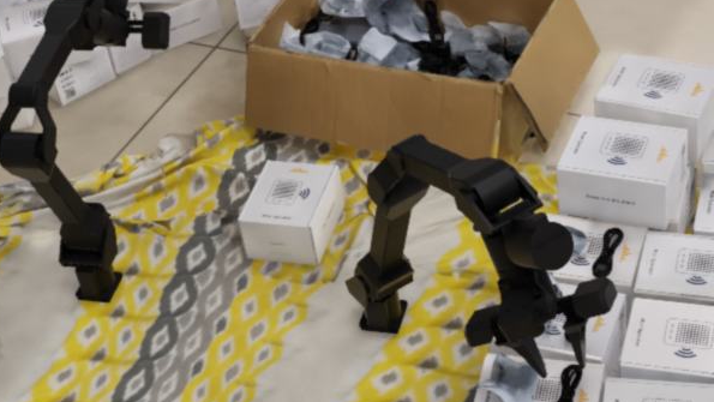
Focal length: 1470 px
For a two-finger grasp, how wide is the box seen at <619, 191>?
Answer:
About 0.19 metres.
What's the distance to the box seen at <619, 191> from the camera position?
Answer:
About 2.11 metres.
